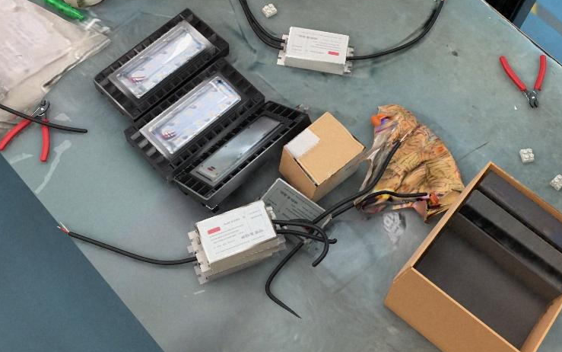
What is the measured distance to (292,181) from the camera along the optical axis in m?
1.304

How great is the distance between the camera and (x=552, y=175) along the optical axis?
1.354 meters

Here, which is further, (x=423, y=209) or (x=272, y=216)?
(x=423, y=209)

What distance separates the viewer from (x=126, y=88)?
1.350 metres

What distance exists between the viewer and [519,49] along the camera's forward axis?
58.05 inches

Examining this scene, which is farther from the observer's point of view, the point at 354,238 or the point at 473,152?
the point at 473,152

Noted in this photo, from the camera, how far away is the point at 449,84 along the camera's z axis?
1.431 m

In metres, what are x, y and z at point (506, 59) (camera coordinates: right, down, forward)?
(0.474, -0.246, 1.463)

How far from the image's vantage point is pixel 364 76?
143.1 centimetres

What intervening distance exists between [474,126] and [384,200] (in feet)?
0.877

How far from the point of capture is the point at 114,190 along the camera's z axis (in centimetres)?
130.3

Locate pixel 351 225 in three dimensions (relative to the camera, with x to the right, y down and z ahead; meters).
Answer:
(0.132, 0.091, 1.294)

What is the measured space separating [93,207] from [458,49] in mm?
815

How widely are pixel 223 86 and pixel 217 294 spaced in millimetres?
405

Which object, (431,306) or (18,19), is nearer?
(431,306)

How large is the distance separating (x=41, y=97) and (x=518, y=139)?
3.122 feet

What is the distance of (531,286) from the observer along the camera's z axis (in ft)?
3.571
